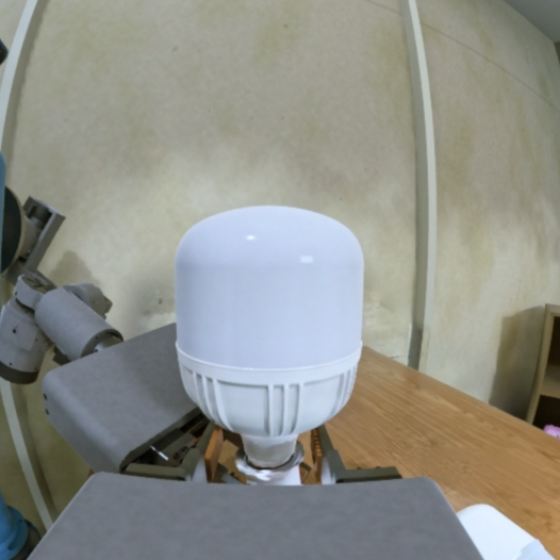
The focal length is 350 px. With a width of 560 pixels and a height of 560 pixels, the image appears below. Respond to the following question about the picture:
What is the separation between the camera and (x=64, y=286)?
42.4 centimetres

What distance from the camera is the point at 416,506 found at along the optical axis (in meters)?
0.087

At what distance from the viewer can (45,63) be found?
26.78 inches

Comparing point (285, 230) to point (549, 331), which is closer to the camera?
point (285, 230)

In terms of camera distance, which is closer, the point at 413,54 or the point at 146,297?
the point at 146,297

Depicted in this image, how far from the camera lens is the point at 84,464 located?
78.2 cm

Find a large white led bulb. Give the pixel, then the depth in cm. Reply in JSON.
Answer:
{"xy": [284, 362], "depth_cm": 13.2}

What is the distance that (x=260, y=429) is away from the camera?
0.466 ft

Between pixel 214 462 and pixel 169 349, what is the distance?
0.114 metres

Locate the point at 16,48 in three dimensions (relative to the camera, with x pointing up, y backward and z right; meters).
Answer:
(0.659, -0.597, -0.691)

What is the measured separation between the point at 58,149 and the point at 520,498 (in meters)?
1.138

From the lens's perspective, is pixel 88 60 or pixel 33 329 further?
pixel 88 60

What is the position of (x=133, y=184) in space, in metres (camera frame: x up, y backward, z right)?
(0.248, -0.797, -0.363)

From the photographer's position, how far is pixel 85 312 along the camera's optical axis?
256 millimetres

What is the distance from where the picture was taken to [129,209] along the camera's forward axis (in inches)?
31.45

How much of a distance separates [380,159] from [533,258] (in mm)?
955

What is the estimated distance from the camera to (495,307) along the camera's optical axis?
4.061 ft

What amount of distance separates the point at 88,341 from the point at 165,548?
0.658ft
